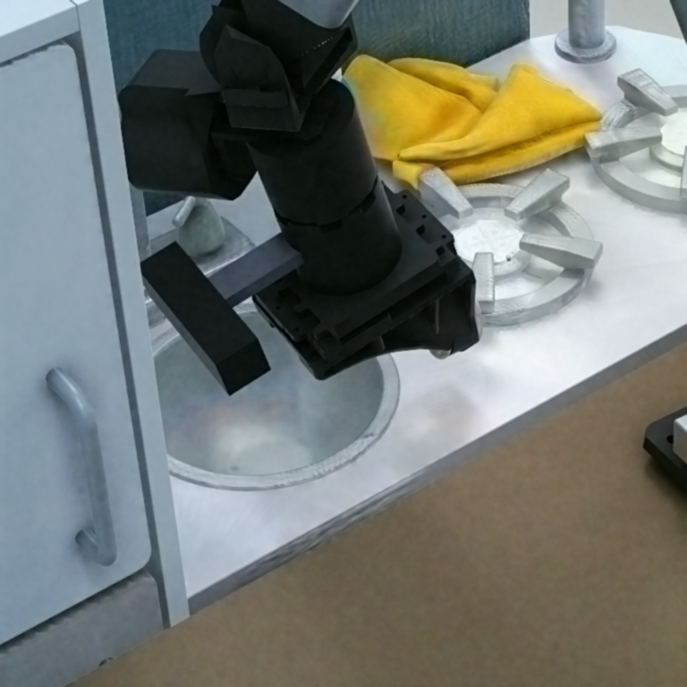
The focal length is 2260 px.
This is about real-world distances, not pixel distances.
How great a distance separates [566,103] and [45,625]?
538 millimetres

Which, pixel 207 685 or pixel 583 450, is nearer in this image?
pixel 207 685

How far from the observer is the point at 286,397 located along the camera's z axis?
1354 millimetres

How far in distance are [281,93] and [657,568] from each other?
0.918 ft

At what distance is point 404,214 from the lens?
3.940 feet

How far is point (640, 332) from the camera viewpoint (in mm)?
1314

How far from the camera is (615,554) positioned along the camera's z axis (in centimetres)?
104.2

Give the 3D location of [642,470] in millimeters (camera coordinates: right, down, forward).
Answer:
(144, 61, 1084)

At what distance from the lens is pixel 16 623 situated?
108.3 centimetres

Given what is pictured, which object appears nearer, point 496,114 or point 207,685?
point 207,685

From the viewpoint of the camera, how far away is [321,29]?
3.391 ft

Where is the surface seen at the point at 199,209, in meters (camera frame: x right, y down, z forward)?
(-0.086, -0.080, 1.350)

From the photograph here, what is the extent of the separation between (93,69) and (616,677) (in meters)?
0.346

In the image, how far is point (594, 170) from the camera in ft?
4.719

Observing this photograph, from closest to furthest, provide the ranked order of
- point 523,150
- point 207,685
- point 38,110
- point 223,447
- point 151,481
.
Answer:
1. point 38,110
2. point 207,685
3. point 151,481
4. point 223,447
5. point 523,150

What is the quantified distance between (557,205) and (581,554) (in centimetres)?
39.8

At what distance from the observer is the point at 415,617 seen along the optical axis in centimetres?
101.9

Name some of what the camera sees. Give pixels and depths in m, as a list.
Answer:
- yellow cloth (445, 114): 1.453 m
